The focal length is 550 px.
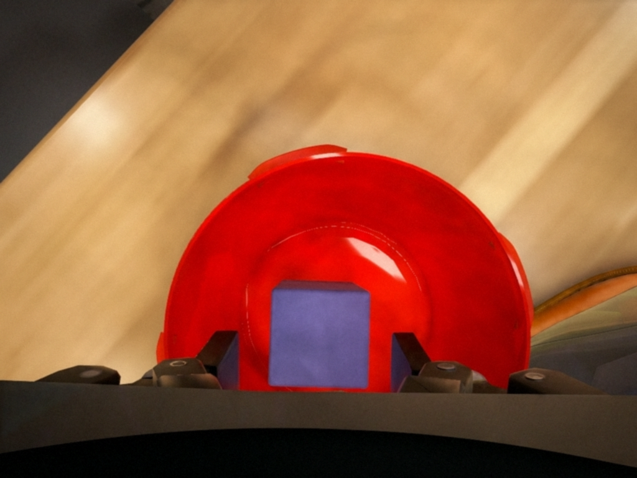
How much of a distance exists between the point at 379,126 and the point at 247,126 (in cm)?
7.0

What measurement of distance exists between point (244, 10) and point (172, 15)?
38 mm

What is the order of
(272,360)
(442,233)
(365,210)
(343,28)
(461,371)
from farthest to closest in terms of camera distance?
(343,28) → (365,210) → (442,233) → (272,360) → (461,371)

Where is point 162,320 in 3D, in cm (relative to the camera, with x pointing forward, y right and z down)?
(28.1, -8.0, 4.2)

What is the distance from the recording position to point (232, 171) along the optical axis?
0.285 meters

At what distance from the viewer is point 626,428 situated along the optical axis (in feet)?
0.057

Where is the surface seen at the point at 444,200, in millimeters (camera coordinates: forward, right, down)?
(222, 51, -16)

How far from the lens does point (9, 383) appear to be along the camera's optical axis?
21mm

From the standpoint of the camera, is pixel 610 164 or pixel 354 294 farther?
pixel 610 164

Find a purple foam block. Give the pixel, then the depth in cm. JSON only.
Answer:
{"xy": [314, 315], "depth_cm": 20.5}

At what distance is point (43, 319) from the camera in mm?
280

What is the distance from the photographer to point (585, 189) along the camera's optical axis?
290 millimetres

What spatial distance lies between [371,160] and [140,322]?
15.0 centimetres

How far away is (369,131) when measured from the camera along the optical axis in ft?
0.946

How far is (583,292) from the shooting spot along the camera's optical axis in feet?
0.918

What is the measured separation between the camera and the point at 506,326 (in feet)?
0.728

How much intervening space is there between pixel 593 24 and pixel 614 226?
109 mm

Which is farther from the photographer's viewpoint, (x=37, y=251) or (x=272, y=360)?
(x=37, y=251)
